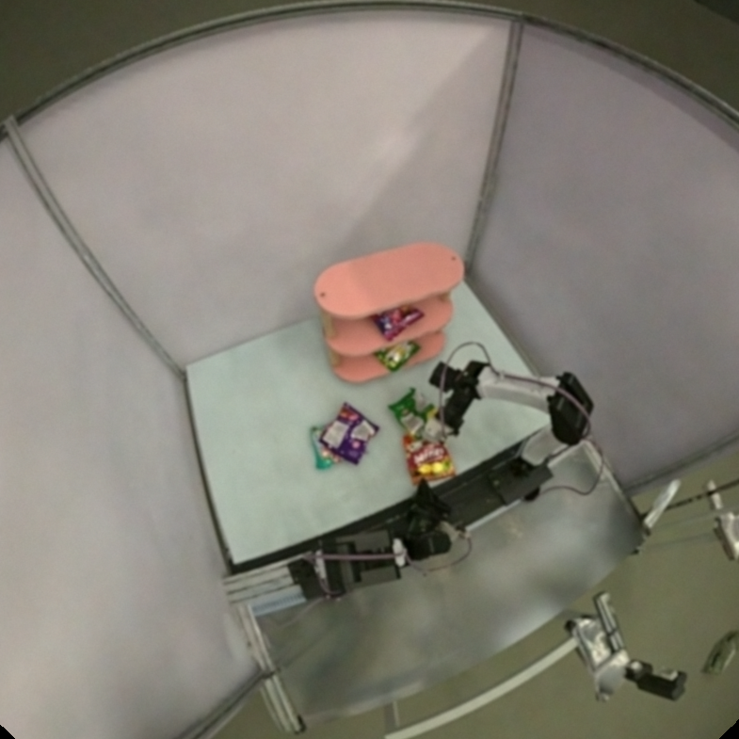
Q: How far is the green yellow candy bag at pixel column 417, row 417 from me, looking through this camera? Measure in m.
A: about 1.041 m
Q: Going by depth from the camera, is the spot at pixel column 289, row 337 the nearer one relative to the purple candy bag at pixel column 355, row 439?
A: no
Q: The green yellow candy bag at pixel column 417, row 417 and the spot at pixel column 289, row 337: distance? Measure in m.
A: about 0.531 m
